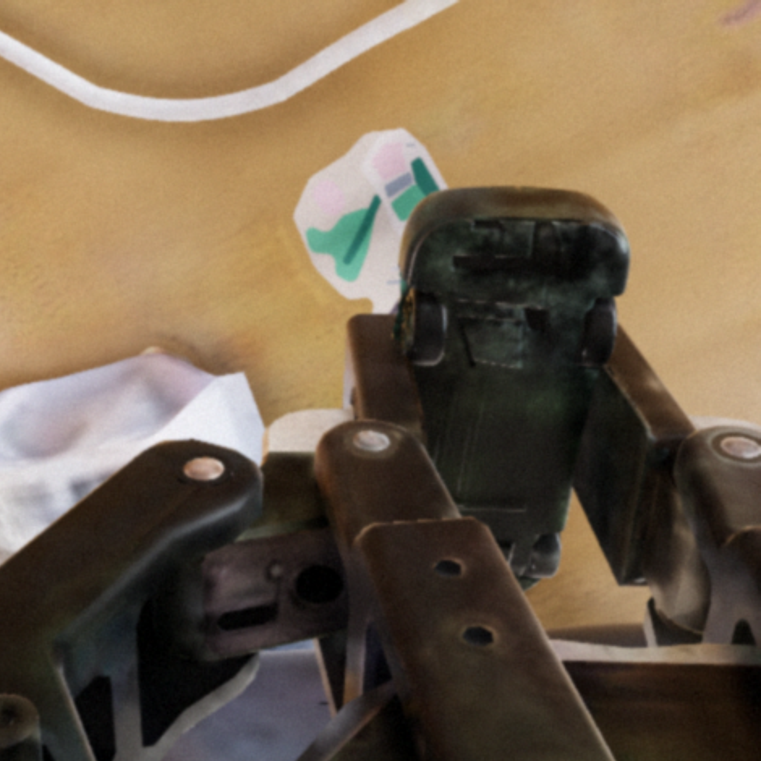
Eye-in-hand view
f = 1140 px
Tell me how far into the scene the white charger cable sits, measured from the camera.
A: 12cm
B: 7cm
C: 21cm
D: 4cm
C
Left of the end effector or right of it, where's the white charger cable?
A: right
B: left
B
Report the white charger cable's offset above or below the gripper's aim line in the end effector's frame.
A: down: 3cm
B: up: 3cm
B
